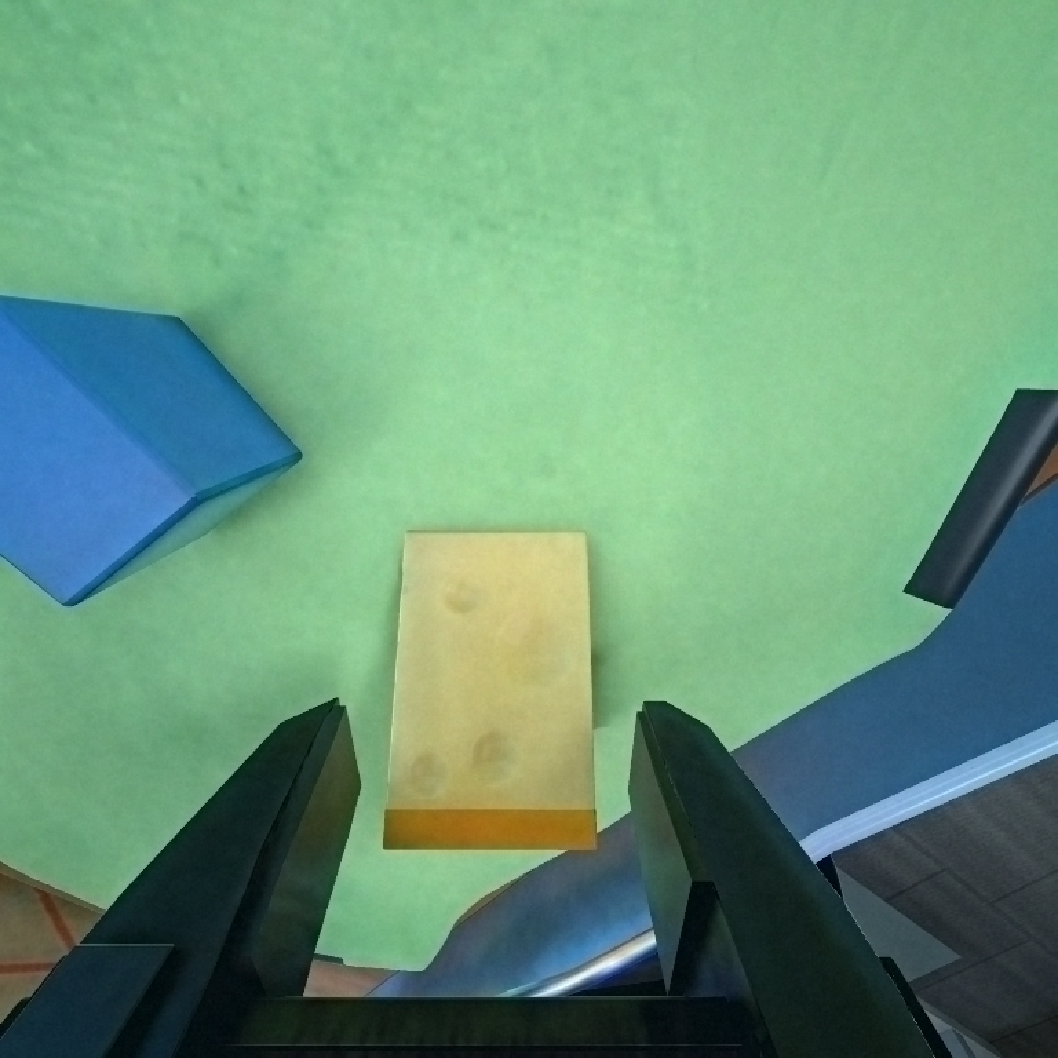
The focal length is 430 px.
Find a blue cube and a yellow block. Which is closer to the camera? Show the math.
Blue cube: at (84, 396), depth: about 5.1 cm
Yellow block: at (525, 756), depth: about 7.6 cm
Compare the depths: 5.1 < 7.6
Answer: blue cube
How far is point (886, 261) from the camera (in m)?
0.071
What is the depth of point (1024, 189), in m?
0.067
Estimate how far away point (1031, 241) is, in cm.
7.0
